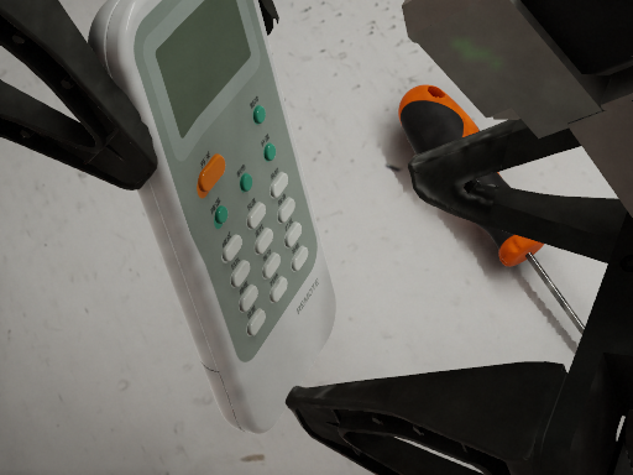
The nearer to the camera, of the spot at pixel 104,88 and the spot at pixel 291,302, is the spot at pixel 104,88.
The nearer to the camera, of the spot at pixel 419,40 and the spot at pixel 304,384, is the spot at pixel 419,40.
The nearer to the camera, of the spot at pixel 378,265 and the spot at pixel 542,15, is the spot at pixel 542,15.
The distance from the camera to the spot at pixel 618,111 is 20.1 cm.
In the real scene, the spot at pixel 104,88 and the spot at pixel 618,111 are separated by 11.5 cm, point to point.
